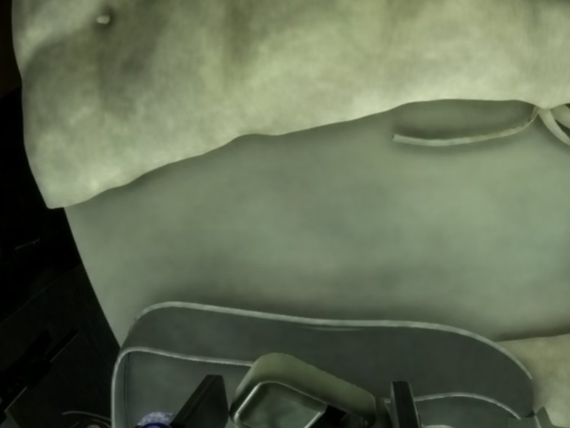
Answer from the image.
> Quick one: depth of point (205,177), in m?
0.224 meters
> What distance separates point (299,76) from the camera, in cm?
13.6 centimeters
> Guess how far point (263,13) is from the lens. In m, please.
0.128 meters
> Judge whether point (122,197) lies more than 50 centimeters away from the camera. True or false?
false
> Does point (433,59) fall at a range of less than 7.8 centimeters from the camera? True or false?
false
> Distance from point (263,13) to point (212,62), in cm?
2.9 centimeters
